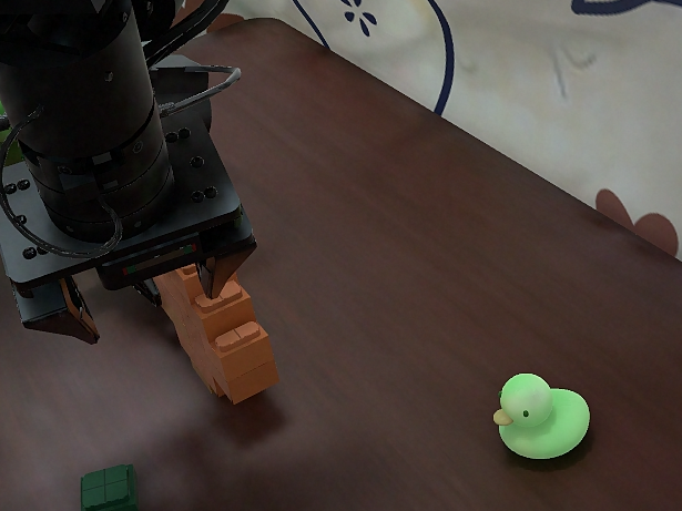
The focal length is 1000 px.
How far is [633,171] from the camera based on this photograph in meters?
0.695

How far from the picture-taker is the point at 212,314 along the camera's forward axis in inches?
22.50

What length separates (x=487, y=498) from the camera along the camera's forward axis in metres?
0.545

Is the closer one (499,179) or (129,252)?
(129,252)

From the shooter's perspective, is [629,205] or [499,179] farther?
[499,179]

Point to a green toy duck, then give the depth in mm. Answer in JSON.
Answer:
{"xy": [545, 409], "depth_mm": 541}

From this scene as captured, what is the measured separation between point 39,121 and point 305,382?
31.6 centimetres

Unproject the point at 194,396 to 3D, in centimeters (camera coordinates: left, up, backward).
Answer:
(9.4, -9.1, -64.4)

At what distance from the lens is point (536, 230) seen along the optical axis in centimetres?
73.1

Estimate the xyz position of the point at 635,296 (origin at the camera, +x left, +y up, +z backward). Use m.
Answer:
(-0.194, -0.027, -0.657)

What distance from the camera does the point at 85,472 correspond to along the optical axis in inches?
23.79

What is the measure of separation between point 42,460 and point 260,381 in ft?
0.485

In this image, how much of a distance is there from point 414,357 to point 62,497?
9.10 inches

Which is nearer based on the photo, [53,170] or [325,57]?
[53,170]

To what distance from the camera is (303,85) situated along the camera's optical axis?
96.8 cm

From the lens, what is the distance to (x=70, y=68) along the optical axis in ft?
1.127

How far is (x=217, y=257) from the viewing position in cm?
45.6

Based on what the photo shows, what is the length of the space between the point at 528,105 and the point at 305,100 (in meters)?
0.244
